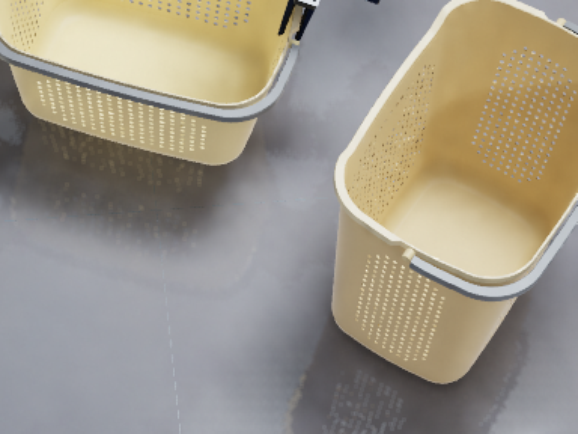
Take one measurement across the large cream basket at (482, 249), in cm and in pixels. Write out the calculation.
Real size ≈ 42.4 cm
Edges: (357, 340), (571, 22)
Size in the image = √((571 − 357)² + (340 − 22)²) = 383 px
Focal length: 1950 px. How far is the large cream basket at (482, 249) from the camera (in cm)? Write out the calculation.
Distance = focal length × real size ÷ size in the image = 1950 × 42.4 ÷ 383 = 215.9 cm
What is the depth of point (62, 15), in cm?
238.7
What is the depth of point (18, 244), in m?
2.293
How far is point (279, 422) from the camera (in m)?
2.198
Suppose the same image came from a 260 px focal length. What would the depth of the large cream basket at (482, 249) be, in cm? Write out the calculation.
Distance = focal length × real size ÷ size in the image = 260 × 42.4 ÷ 383 = 28.8 cm
